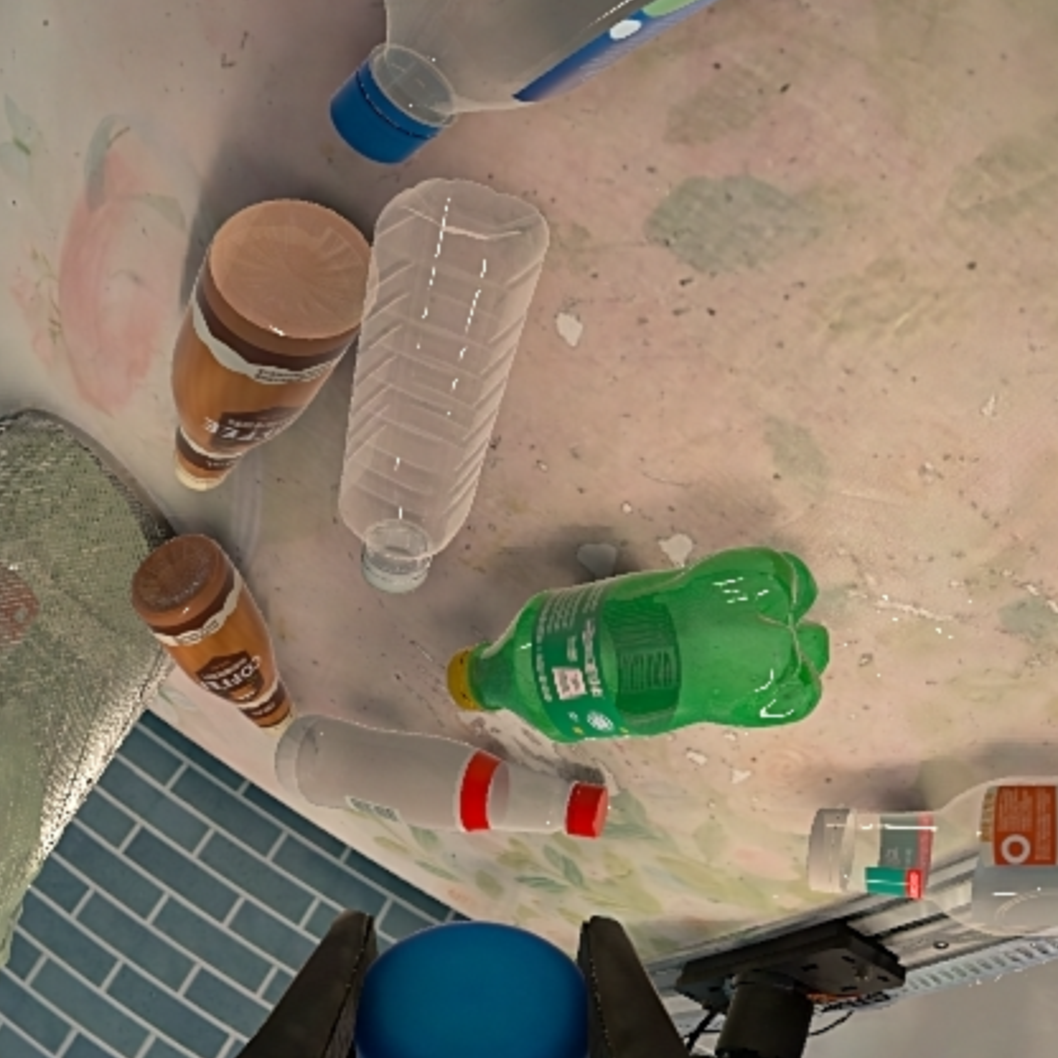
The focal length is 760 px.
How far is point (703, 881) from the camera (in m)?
0.455
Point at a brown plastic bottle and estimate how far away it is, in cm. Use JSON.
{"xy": [247, 382], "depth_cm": 22.7}
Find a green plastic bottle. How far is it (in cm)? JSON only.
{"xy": [731, 659], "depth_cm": 22.9}
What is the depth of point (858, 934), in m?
0.424
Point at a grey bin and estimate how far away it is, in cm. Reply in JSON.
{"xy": [120, 481], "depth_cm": 39.8}
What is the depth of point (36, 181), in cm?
27.1
